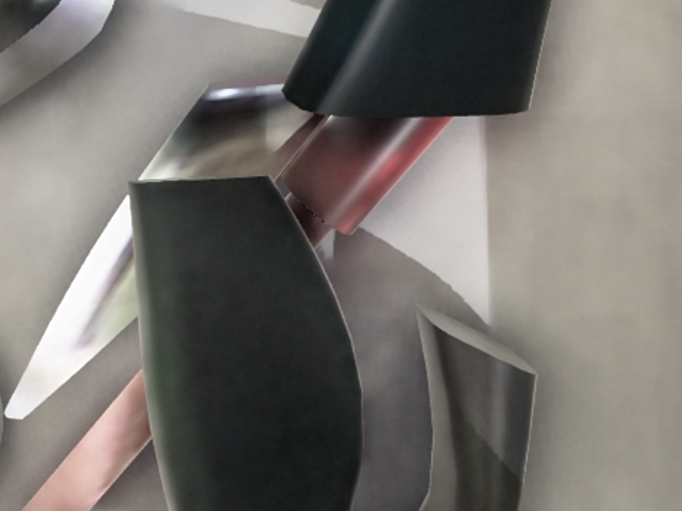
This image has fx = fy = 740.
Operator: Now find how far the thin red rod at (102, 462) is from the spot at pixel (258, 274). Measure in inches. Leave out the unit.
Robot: 1.9
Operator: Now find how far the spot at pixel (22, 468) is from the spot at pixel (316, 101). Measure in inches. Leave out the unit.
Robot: 3.3
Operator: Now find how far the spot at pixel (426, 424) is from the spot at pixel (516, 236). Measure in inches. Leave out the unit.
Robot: 1.3
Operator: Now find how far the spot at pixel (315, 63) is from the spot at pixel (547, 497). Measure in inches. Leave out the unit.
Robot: 3.0
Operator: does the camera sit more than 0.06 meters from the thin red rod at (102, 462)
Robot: Yes.
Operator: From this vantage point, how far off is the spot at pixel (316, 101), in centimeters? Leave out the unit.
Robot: 7.6
